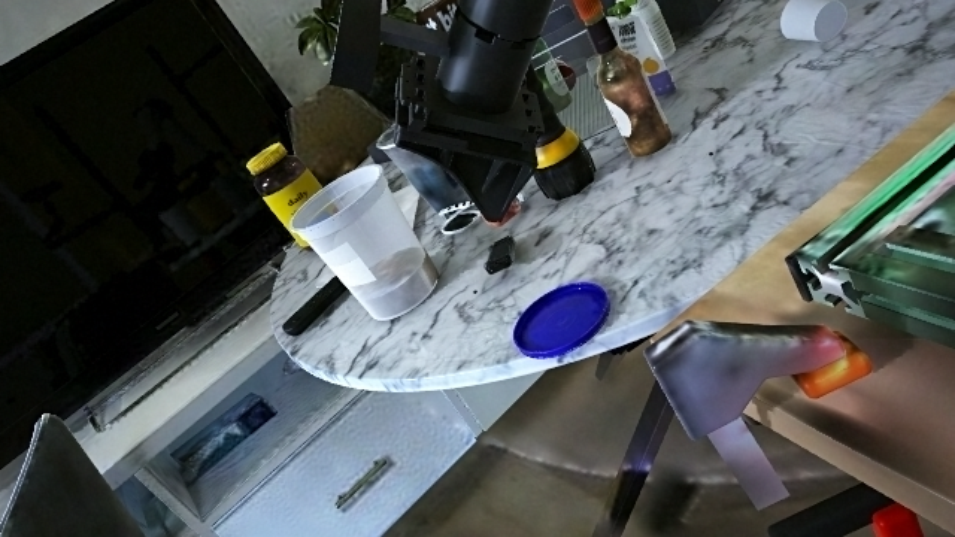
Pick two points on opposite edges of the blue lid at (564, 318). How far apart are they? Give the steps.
Real span ≈ 8.8 cm
Edge pixels: (514, 344), (607, 297)
Span in pixels = √((607 - 514)² + (344 - 297)²) = 104 px
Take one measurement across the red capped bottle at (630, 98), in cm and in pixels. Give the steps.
Real span ≈ 15.7 cm
Edge pixels: (593, 16), (655, 153)
Span in pixels = √((655 - 593)² + (153 - 16)²) = 150 px
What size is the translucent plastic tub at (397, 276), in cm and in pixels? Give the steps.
Real span ≈ 17.0 cm
Edge pixels: (328, 185), (405, 313)
Span in pixels = √((405 - 328)² + (313 - 185)²) = 149 px
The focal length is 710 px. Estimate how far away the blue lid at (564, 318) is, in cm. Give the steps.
Distance from the camera = focal length · real span / span in pixels = 710 · 8.8 / 104 = 60.1 cm
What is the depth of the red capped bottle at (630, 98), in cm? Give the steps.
Distance from the camera = focal length · real span / span in pixels = 710 · 15.7 / 150 = 74.3 cm
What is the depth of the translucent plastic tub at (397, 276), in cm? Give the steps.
Distance from the camera = focal length · real span / span in pixels = 710 · 17.0 / 149 = 81.0 cm
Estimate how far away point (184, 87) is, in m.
1.443
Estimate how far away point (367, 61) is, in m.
0.420
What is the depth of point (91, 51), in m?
1.362
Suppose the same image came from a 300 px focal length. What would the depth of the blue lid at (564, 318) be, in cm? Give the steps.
Distance from the camera = focal length · real span / span in pixels = 300 · 8.8 / 104 = 25.4 cm
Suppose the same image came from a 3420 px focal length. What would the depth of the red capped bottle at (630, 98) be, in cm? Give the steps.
Distance from the camera = focal length · real span / span in pixels = 3420 · 15.7 / 150 = 358.0 cm
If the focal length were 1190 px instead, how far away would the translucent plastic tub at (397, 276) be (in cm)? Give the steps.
Distance from the camera = focal length · real span / span in pixels = 1190 · 17.0 / 149 = 135.8 cm
